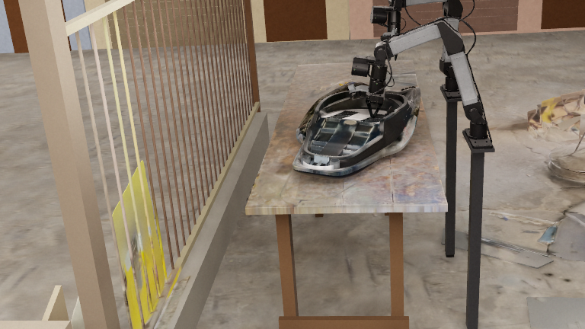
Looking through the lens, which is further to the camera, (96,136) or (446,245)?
(446,245)

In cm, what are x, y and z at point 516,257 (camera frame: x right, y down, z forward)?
(107.4, 44.5, 339.8)

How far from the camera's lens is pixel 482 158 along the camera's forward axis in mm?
2618

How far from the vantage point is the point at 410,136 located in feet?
8.321

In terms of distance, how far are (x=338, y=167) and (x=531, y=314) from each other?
48.86 inches

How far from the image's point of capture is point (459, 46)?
96.60 inches

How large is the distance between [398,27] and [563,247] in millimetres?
1398

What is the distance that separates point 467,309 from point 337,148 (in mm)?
957

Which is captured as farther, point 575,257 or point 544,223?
point 544,223

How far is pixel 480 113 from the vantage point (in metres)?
2.542

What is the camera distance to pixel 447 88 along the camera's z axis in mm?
3163

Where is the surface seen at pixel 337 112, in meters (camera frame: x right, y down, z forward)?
(0.177, -0.204, 2.760)

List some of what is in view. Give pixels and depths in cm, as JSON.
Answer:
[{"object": "boat-shaped shell", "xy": [337, 148], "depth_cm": 244.9}]

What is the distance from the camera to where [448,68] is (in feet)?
10.165

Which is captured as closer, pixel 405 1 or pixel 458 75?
pixel 458 75

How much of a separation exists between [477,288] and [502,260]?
65.4cm

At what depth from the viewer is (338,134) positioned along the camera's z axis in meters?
2.531

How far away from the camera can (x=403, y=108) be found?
263.5cm
